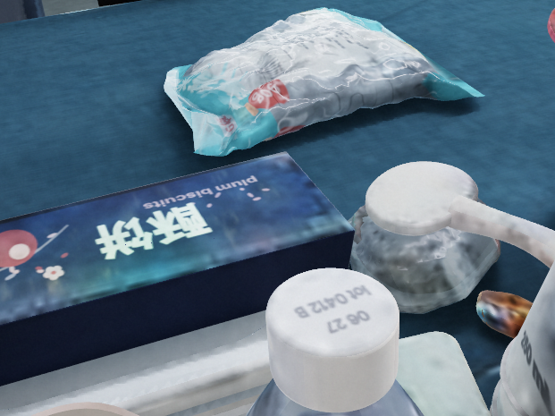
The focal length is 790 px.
range the snack bag at 340,63 to the dark blue box at 149,244 - 31.6 cm
which farther the snack bag at 340,63 or the dark blue box at 149,244 - The snack bag
point 396,364 depth (from camera) - 20.1 cm
point 264,267 depth estimate - 26.4 cm
